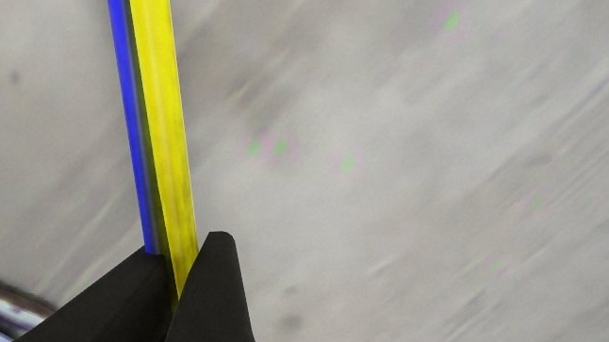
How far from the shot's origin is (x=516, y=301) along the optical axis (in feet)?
0.507

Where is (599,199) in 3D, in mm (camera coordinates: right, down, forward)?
(69, 7, 139)

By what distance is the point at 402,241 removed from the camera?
0.453 feet

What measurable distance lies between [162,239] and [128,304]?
14mm

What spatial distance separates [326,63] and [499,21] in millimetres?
33

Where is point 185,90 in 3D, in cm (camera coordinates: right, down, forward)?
(-2.2, -1.5, 11.0)

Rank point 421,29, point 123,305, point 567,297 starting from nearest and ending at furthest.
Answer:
point 123,305, point 421,29, point 567,297

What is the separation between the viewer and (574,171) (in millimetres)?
134

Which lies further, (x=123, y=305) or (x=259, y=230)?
(x=259, y=230)

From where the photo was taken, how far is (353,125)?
119 millimetres

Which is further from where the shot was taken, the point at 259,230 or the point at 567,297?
the point at 567,297

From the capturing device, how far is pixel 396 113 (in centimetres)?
11.9

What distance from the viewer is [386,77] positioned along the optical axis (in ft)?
0.375

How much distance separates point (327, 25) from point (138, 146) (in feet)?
0.169

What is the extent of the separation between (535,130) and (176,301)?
0.085 meters

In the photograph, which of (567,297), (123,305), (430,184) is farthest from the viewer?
(567,297)

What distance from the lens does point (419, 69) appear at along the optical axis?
0.114 metres

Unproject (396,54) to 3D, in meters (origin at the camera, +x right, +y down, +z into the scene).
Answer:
(0.017, -0.022, 0.112)

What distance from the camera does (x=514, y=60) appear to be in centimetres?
11.6

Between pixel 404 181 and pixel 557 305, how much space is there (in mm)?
63

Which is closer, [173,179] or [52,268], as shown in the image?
[173,179]

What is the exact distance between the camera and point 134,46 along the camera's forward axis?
0.204ft

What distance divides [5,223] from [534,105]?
112mm
